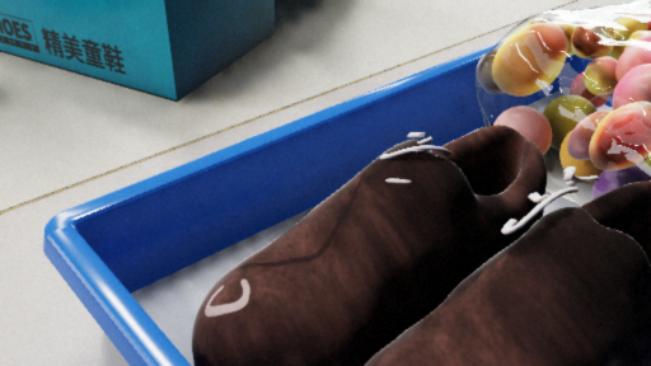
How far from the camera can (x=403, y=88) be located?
41.6 centimetres

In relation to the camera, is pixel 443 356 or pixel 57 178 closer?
pixel 443 356

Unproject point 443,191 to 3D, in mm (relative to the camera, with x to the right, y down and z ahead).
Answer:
(45, 3, 282)

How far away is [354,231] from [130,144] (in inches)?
9.69

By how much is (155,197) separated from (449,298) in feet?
0.468

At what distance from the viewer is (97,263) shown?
29.3 cm

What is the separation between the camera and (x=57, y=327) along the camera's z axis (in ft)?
1.154

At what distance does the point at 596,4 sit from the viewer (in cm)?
69.2

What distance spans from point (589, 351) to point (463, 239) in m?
0.065

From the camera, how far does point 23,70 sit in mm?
567

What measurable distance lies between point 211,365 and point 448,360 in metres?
0.085

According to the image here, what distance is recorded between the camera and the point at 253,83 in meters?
0.554

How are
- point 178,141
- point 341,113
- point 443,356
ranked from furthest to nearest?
point 178,141, point 341,113, point 443,356

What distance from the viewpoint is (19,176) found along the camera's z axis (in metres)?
0.452

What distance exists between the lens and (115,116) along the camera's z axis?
51.2cm

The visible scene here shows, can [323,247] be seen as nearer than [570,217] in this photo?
No

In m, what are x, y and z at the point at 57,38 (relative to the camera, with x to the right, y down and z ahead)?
(-0.198, -0.107, 0.551)

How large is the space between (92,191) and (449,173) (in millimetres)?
243

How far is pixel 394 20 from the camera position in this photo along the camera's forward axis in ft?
2.139

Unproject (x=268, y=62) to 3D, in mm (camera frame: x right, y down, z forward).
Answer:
(-44, -94, 582)

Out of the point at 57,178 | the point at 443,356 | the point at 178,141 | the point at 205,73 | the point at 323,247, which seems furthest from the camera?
the point at 205,73

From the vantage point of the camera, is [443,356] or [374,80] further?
[374,80]

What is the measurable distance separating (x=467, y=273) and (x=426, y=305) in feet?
0.072
